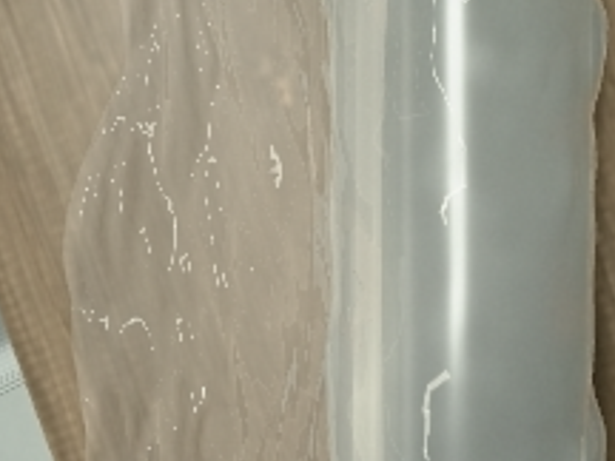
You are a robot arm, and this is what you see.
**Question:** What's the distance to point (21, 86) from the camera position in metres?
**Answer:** roughly 0.222m

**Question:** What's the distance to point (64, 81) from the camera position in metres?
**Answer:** roughly 0.221m

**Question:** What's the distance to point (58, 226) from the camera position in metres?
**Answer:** roughly 0.223m

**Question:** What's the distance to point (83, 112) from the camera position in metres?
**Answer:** roughly 0.221m

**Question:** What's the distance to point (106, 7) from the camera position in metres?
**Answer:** roughly 0.218m

